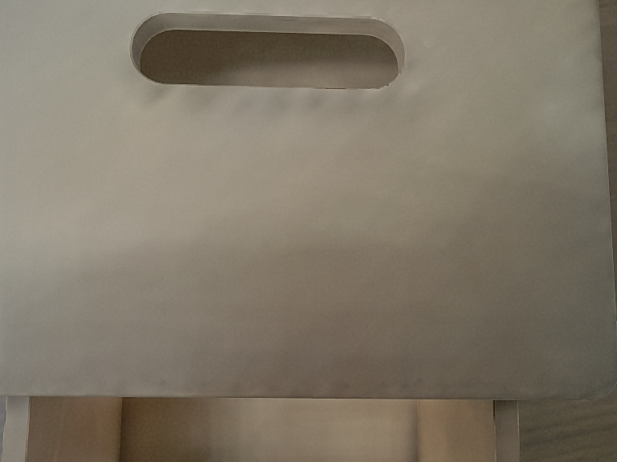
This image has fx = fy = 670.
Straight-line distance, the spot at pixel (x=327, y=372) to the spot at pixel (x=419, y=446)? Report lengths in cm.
10.6

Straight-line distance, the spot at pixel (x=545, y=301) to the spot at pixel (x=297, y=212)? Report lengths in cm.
5.6

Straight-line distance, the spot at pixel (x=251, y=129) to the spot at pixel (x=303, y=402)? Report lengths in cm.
12.0

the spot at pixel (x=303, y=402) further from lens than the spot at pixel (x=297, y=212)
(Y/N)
Y

